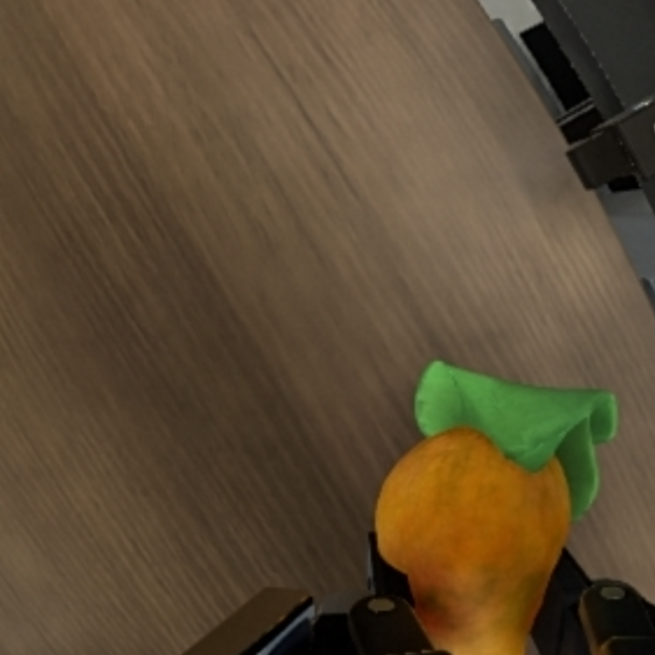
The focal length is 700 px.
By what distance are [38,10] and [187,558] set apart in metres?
0.174

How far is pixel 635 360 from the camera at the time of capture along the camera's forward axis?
196 mm

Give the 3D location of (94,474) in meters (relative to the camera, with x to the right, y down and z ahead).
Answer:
(-0.071, 0.044, 0.199)

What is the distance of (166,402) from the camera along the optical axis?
0.645 feet

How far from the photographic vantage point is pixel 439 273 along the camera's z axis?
0.193m

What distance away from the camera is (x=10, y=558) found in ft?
0.664

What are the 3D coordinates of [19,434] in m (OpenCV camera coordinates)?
(-0.095, 0.032, 0.197)

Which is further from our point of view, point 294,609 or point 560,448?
point 560,448

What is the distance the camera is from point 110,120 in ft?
0.613

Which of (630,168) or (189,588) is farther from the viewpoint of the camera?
(189,588)

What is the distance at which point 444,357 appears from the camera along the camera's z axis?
7.71 inches

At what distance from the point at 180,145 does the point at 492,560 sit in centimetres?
13.5

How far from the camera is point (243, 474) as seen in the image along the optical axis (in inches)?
7.85

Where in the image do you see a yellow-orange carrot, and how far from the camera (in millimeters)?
(518, 458), 129 millimeters

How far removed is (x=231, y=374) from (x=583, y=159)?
0.364 ft

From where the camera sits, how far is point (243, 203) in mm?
190

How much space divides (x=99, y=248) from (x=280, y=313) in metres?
0.056

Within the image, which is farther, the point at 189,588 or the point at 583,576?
the point at 189,588
